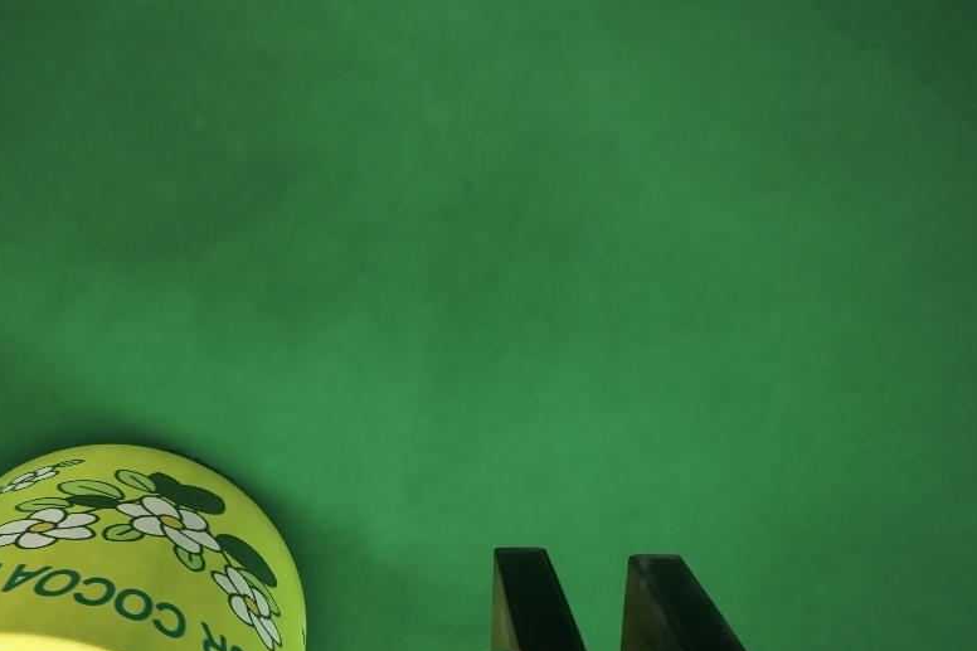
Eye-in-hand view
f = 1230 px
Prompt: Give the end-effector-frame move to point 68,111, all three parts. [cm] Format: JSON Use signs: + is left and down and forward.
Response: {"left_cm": 9, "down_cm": -6, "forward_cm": 10}

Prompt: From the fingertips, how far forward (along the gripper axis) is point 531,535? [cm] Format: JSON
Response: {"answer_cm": 10}

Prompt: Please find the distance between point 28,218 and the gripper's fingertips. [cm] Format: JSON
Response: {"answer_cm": 15}

